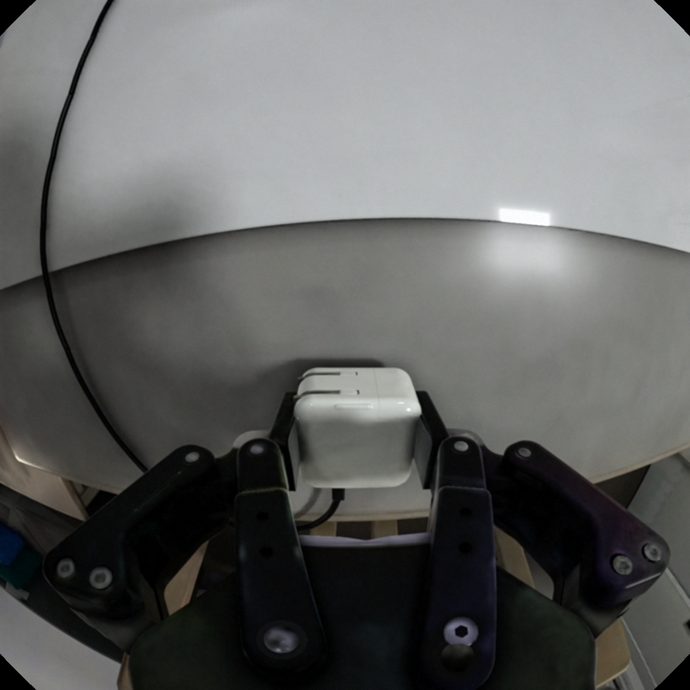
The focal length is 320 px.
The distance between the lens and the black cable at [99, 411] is 14 centimetres.
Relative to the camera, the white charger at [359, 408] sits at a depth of 10 centimetres.
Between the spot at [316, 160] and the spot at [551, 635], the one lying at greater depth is the spot at [316, 160].
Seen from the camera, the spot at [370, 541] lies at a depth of 6 centimetres.
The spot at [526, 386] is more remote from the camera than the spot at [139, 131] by 5 centimetres.
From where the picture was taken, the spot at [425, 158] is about 10 centimetres away.
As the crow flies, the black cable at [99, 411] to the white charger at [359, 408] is 15 centimetres.
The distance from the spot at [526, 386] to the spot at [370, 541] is 12 centimetres.
